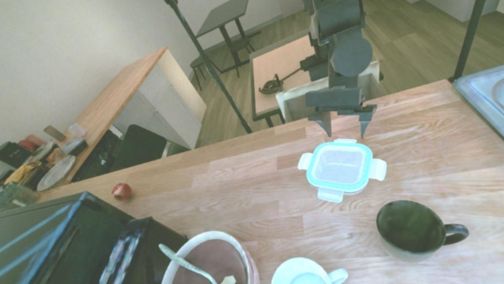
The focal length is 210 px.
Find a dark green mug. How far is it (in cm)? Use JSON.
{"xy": [407, 223], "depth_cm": 38.4}
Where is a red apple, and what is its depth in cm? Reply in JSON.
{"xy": [124, 189], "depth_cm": 80.2}
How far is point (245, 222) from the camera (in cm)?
55.8
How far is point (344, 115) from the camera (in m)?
0.652
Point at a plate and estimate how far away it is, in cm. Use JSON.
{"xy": [68, 161], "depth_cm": 132.1}
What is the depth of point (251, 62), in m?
1.524
